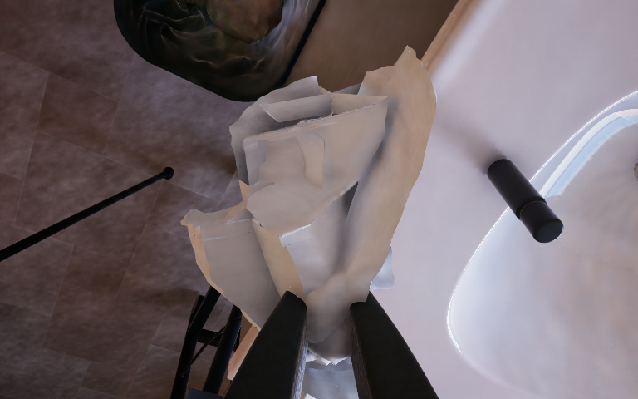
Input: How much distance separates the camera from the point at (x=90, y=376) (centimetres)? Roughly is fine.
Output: 155
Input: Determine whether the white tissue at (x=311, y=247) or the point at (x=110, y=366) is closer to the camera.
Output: white tissue at (x=311, y=247)
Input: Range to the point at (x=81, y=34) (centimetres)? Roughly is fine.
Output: 96
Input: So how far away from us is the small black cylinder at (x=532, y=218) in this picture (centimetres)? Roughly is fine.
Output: 24
